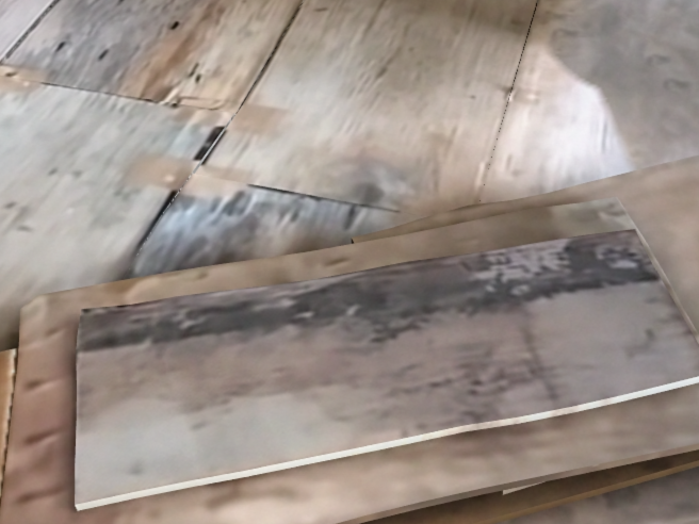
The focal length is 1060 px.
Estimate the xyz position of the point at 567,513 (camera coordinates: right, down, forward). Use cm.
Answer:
(5.1, 5.9, 24.4)

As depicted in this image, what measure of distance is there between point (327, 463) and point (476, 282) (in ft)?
0.228

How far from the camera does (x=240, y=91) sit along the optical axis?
0.404 m

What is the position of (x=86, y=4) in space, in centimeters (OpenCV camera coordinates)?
(-11.0, -10.7, 45.2)

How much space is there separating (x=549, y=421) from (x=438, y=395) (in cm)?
2.7

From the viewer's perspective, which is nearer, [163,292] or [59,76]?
[163,292]

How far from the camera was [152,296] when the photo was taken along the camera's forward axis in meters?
0.301

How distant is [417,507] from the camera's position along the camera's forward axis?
0.783ft

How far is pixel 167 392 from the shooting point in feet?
0.881

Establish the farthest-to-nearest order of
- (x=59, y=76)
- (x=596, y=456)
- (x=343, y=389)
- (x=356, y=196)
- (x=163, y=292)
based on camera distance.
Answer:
(x=59, y=76) > (x=356, y=196) > (x=163, y=292) > (x=343, y=389) > (x=596, y=456)

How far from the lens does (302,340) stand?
0.911ft

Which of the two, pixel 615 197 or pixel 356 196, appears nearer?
pixel 615 197

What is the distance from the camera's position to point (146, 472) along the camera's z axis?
250mm

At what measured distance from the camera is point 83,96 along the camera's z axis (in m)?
0.402

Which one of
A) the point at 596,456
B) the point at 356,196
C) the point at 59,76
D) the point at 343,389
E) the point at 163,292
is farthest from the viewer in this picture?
the point at 59,76

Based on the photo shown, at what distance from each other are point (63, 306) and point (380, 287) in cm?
9.0

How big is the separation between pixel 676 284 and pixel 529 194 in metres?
0.080

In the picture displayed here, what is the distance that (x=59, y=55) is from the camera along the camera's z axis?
423mm

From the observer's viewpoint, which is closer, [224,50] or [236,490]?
[236,490]

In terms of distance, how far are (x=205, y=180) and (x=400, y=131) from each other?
74mm

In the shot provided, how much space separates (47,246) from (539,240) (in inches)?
6.06

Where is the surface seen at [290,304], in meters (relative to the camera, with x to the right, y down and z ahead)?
(-0.016, 0.012, 0.289)

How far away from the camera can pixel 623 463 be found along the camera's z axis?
24.2cm
